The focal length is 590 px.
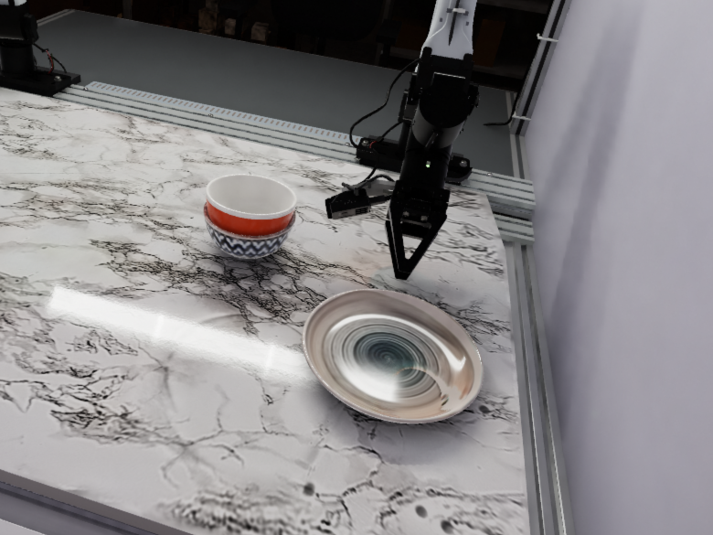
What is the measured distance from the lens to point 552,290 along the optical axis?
828 millimetres

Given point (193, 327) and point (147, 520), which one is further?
point (193, 327)

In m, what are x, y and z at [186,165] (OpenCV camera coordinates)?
(-0.282, -0.168, 0.935)

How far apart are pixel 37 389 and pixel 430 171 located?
0.49 metres

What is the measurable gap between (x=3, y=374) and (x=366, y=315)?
390mm

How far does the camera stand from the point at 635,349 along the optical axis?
54.6cm

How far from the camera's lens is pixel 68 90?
3.636ft

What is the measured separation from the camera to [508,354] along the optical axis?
710 mm

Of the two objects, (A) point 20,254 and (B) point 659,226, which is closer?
(B) point 659,226

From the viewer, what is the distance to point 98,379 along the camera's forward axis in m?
0.57

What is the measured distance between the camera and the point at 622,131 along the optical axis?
695mm

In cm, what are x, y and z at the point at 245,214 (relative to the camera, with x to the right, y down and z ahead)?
(-13.3, -6.4, 68.4)

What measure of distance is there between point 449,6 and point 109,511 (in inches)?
26.67

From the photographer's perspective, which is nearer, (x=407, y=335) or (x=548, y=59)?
(x=407, y=335)

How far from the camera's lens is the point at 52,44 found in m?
1.30

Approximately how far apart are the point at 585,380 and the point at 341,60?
110.9cm

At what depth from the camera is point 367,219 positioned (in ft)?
2.94

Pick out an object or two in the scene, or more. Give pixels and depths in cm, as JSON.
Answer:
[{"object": "patterned bowl", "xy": [240, 250], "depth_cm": 71.7}, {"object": "ringed plate", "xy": [358, 350], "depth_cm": 65.6}]
